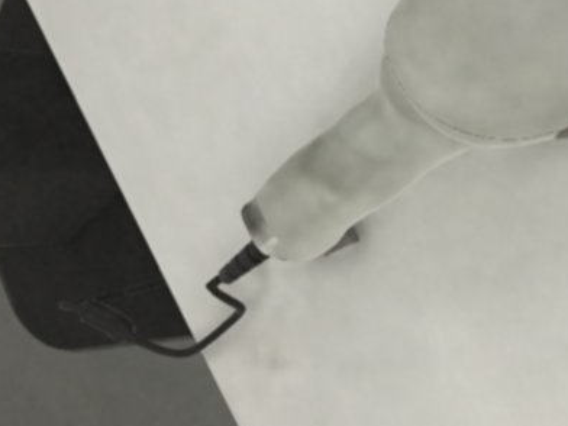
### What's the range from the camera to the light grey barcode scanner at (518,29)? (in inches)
12.6 inches

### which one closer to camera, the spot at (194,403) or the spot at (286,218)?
The spot at (286,218)

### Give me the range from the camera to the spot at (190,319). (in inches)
20.0 inches

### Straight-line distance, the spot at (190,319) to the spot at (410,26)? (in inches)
9.1 inches

